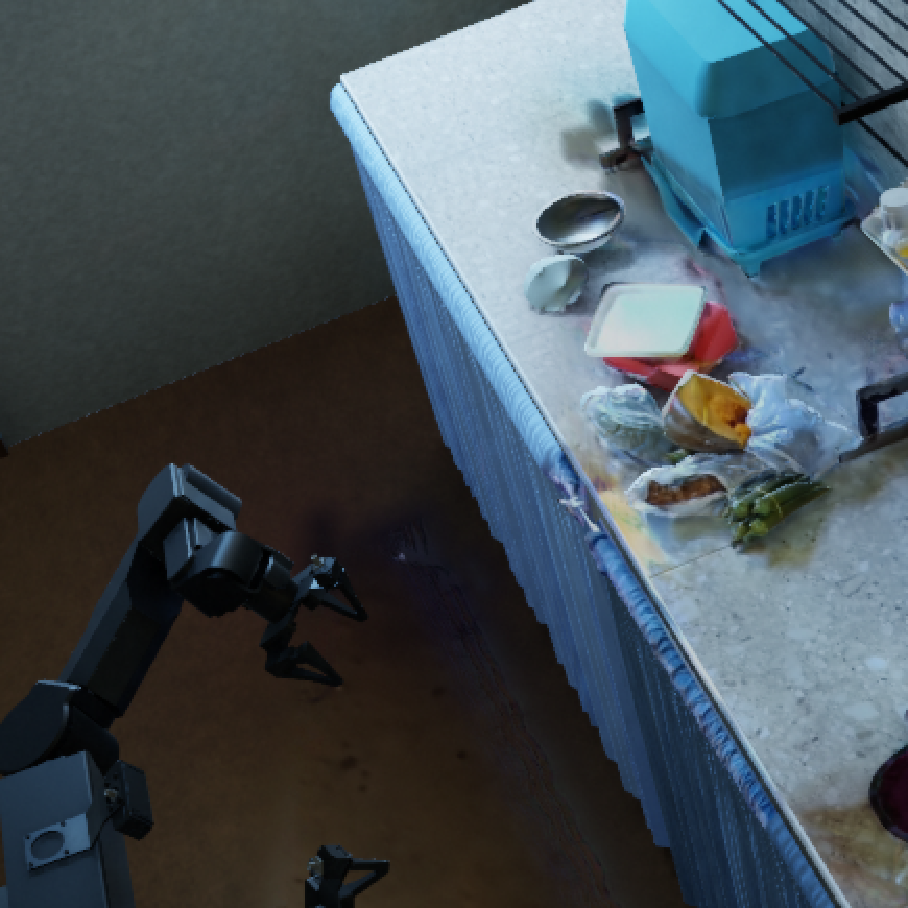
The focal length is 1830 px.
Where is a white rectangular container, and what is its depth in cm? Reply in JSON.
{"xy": [660, 307], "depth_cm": 275.6}
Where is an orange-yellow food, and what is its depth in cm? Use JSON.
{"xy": [714, 403], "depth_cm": 252.8}
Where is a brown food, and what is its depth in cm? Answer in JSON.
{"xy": [664, 497], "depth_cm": 248.7}
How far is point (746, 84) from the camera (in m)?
2.646
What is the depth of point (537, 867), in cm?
332.6
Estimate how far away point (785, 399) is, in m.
2.524
